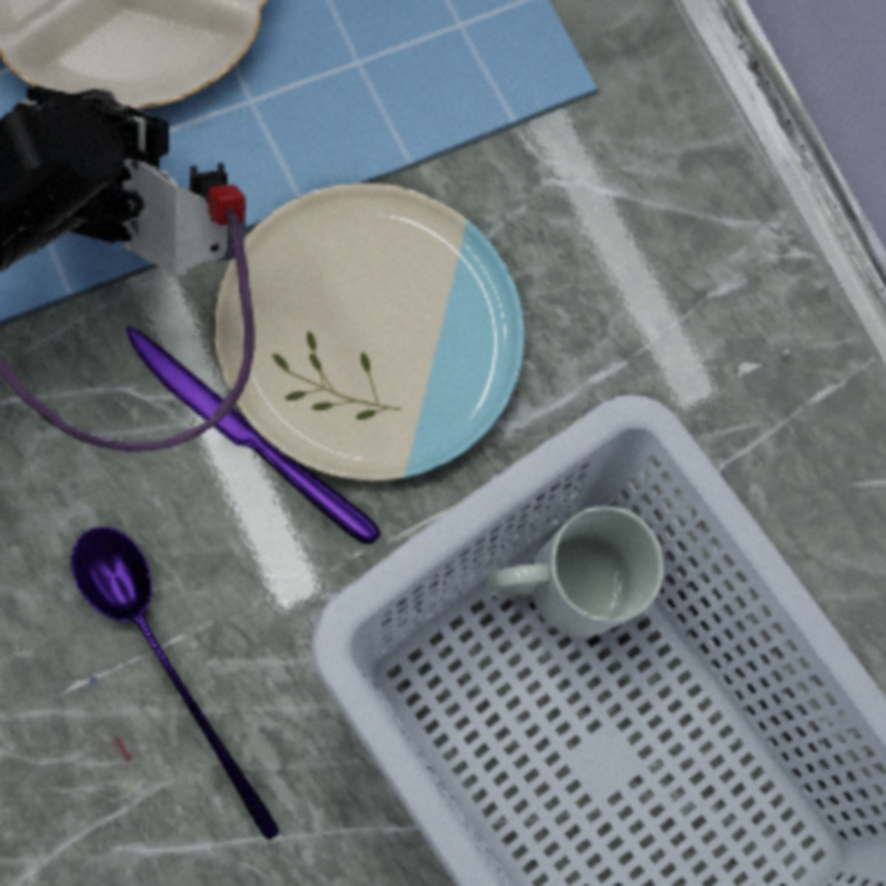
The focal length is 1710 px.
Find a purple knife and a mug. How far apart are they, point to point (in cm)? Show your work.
Purple knife: at (334, 502), depth: about 111.6 cm
Mug: at (580, 594), depth: about 111.7 cm
Offset across the image: about 17.1 cm
Depth offset = 111.7 - 111.6 = 0.1 cm
Straight-line distance = sqrt(offset across the image^2 + depth offset^2) = sqrt(17.1^2 + 0.1^2) = 17.1 cm
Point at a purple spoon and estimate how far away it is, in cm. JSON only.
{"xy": [101, 575], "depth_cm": 107.6}
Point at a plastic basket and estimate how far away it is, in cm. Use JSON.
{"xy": [500, 507], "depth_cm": 102.3}
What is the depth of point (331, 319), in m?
1.160
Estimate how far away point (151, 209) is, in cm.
102.8
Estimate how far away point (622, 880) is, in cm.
106.5
